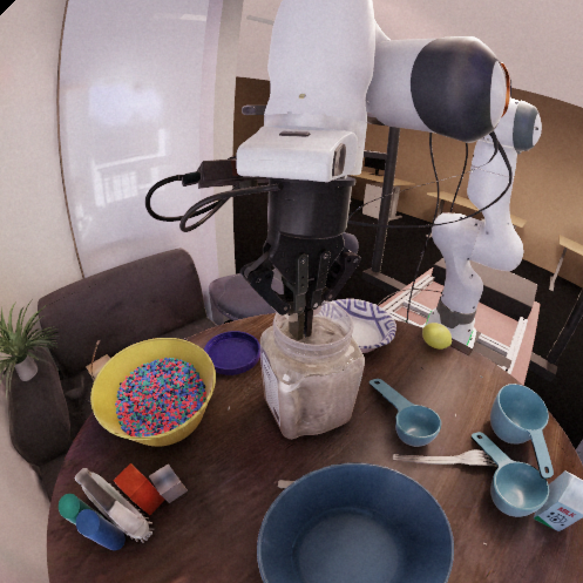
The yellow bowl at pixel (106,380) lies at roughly 35.1 cm from the camera.
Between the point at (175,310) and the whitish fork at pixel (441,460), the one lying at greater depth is the point at (175,310).
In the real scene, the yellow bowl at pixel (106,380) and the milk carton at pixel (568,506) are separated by 61.4 cm, point to point.
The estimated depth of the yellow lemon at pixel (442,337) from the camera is 47.7 cm.
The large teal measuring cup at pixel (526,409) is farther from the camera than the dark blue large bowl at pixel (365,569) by 13.4 cm.
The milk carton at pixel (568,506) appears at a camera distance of 16.6 cm.
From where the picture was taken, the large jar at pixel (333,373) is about 29.5 cm away.
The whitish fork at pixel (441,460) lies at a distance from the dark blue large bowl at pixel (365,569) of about 17.3 cm.
